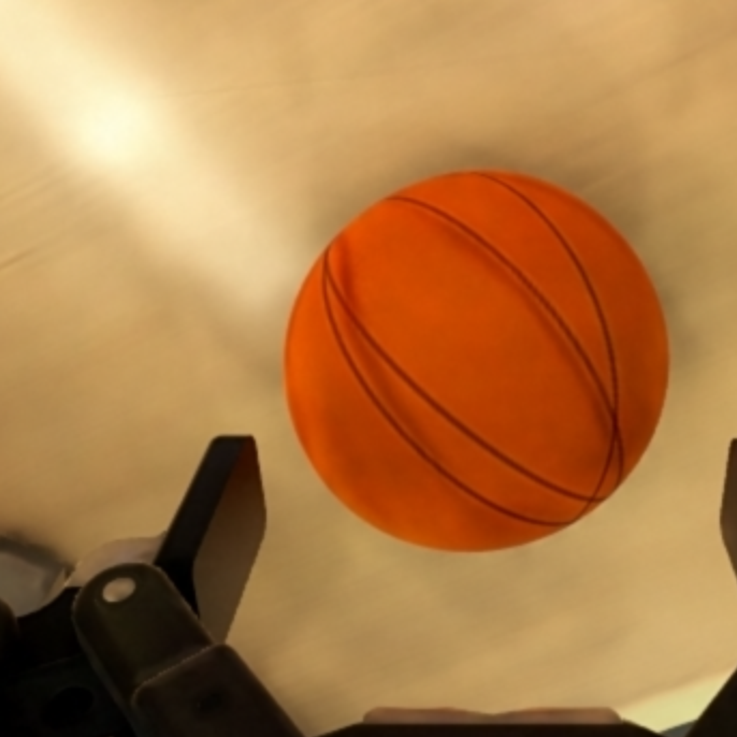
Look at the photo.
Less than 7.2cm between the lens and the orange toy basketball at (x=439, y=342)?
no

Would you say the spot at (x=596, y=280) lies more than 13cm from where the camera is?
yes

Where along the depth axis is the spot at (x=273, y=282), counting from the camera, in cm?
25.2cm

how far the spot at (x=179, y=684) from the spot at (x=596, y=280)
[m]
0.110m

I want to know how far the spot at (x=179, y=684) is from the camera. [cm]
10.4cm

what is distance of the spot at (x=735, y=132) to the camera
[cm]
21.6cm

